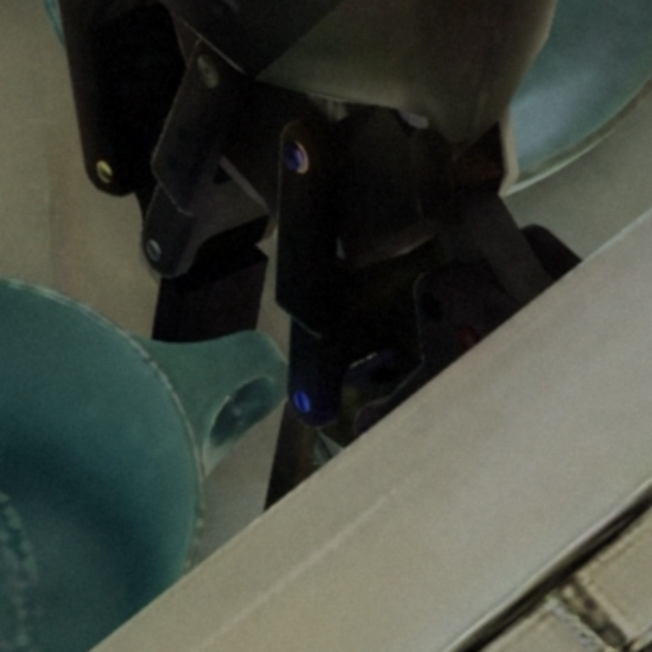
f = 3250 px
1. Where along the depth axis is the surface at column 68, row 480, counting from the camera (centimeters)? Digits only.
67.8
2. Please tell me the depth of the surface at column 66, row 331 as seen from the camera. (in centimeters) Digits only.
64.4
3. Find the depth of the surface at column 443, row 65. (in centimeters) Digits only.
54.1
